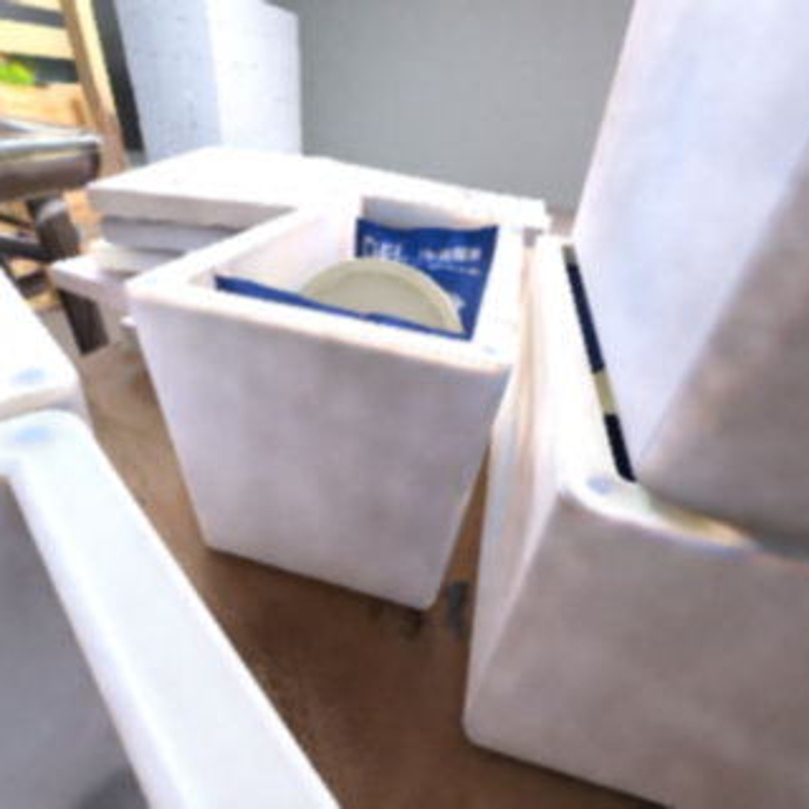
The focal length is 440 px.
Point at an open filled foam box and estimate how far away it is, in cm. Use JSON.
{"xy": [337, 481], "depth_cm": 18.8}
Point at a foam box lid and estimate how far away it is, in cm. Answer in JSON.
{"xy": [279, 190], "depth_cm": 33.0}
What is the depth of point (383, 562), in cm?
21.3
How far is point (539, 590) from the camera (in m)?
0.115
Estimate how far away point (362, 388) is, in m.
0.156
